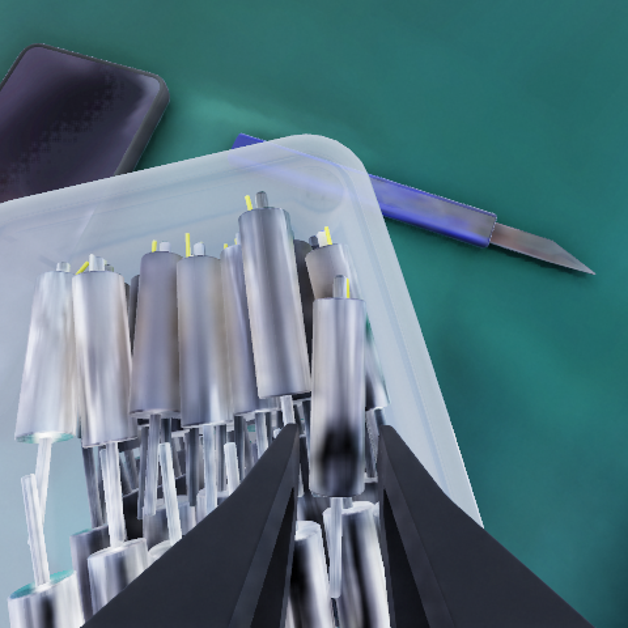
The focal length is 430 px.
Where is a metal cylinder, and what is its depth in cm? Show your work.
Pixel: (342, 357)
Edge pixels: (335, 597), (339, 274)
Span in pixels = √((339 - 335)² + (597 - 274)²) = 323 px
True span ≈ 8.3 cm
Distance from the camera = focal length · true span / span in pixels = 430 · 8.3 / 323 = 11.0 cm
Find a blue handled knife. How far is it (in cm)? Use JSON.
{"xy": [386, 191], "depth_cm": 19.6}
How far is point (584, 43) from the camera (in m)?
0.23
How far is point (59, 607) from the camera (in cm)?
10.3
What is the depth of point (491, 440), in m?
0.17
